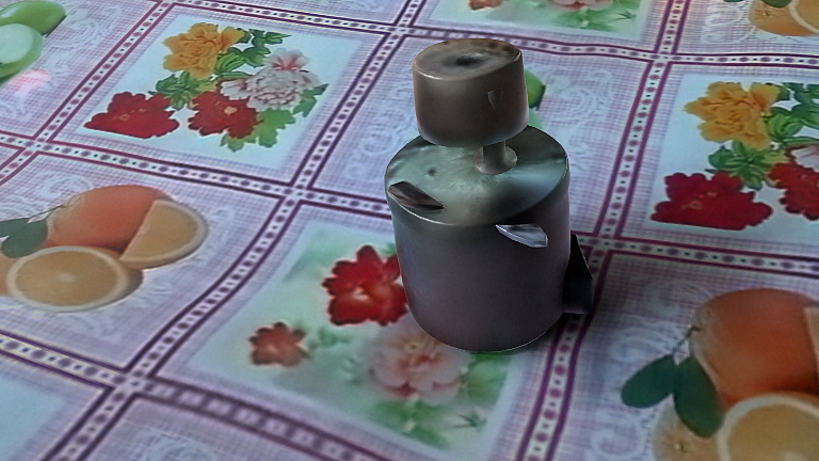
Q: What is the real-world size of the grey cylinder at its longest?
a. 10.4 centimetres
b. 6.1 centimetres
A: a.
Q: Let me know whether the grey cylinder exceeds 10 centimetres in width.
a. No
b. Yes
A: a.
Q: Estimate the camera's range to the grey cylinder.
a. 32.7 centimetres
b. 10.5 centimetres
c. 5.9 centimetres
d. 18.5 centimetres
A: a.
